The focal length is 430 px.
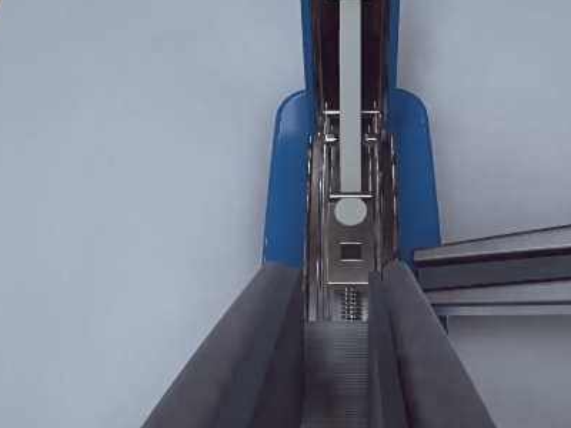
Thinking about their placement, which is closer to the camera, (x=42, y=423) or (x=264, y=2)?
(x=42, y=423)

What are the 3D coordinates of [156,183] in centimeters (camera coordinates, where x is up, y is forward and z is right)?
(1.2, 15.2, -4.7)

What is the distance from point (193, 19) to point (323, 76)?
0.321ft

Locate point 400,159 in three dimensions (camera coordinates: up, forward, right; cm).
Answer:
(1.7, 12.8, 3.4)

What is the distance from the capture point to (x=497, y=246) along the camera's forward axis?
87mm

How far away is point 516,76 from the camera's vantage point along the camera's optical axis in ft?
0.478

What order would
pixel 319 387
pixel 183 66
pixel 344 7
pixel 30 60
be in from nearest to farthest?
1. pixel 319 387
2. pixel 344 7
3. pixel 183 66
4. pixel 30 60

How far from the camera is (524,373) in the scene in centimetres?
11.0

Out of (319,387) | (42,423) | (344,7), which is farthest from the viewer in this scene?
(42,423)

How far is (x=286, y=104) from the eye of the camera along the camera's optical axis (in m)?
0.142

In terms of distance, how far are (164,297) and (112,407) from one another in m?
0.042

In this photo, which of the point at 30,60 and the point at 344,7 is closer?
the point at 344,7

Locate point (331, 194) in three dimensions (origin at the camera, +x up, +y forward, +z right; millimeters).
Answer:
(5, 104, 11)

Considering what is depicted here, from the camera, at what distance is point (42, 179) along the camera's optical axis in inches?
6.46

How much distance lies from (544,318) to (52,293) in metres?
0.172

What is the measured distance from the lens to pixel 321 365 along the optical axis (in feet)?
0.230

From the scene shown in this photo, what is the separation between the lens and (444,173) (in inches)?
5.35

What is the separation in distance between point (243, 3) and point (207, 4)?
17 mm

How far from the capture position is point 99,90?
0.174m

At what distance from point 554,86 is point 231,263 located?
13.8 centimetres

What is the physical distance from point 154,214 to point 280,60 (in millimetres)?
74

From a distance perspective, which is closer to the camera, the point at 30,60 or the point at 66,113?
the point at 66,113

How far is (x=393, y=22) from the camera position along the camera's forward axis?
97 mm
